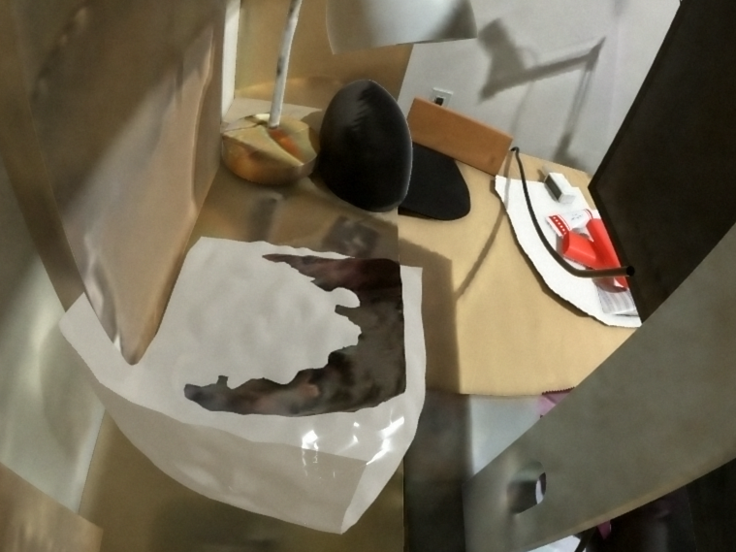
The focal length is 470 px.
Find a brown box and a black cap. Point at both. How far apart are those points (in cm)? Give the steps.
Brown box: at (462, 143), depth ≈ 66.0 cm
Black cap: at (350, 130), depth ≈ 51.4 cm
Difference across the image ≈ 16.4 cm
Depth difference = 66.0 - 51.4 = 14.6 cm
Distance = √(difference across the image² + depth difference²) = √(16.4² + 14.6²) = 22.0 cm
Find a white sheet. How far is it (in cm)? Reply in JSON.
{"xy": [259, 345], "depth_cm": 35.6}
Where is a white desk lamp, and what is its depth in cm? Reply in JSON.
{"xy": [378, 0], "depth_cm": 26.2}
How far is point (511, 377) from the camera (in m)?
0.449
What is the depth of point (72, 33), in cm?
15.5
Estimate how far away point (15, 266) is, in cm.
18.7
